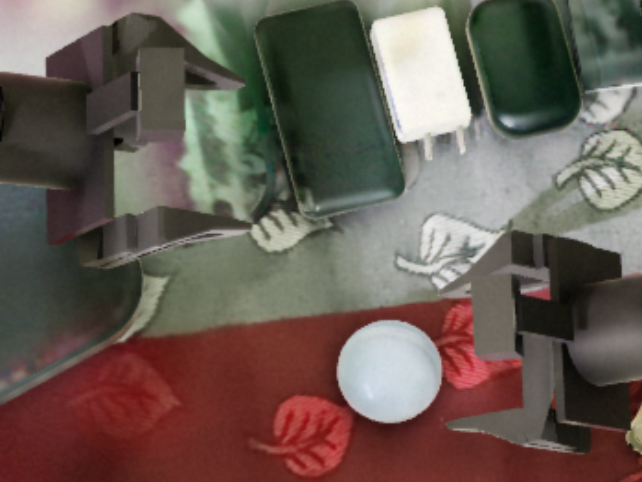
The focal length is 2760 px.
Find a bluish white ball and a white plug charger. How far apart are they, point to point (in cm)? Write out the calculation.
Bluish white ball: at (379, 381), depth ≈ 159.0 cm
White plug charger: at (403, 52), depth ≈ 165.9 cm
Difference in the image plane ≈ 19.2 cm
Depth difference = 165.9 - 159.0 = 6.9 cm
Total distance = sqrt(difference in the image plane^2 + depth difference^2) = sqrt(19.2^2 + 6.9^2) = 20.4 cm
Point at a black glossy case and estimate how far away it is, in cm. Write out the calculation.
Pixel: (536, 52)
Opposite edges: (478, 76), (570, 53)
Apparent span = sqrt((570 - 478)^2 + (76 - 53)^2) = 95 px
Actual span ≈ 5.7 cm
Distance = focal length * actual span / apparent span = 2760 * 5.7 / 95 = 165.6 cm
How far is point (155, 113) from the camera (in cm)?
134.9
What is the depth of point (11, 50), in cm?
165.6
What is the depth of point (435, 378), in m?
1.605
